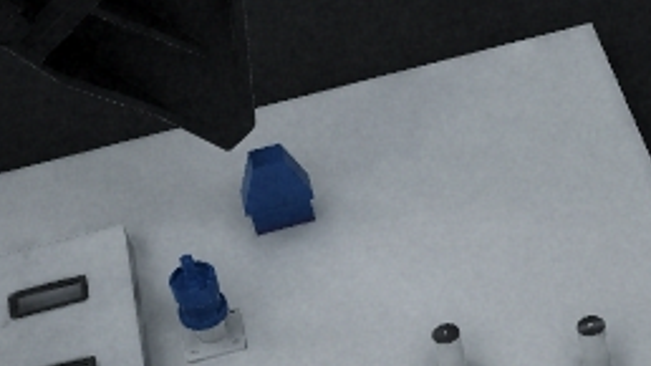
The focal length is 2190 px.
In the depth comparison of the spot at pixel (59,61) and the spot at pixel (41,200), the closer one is the spot at pixel (59,61).
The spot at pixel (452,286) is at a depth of 64 cm.
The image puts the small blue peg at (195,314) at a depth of 63 cm.
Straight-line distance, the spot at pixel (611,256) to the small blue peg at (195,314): 12 cm.
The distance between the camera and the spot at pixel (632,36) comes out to 72 cm.
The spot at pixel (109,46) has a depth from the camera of 60 cm.
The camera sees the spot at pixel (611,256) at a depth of 63 cm.
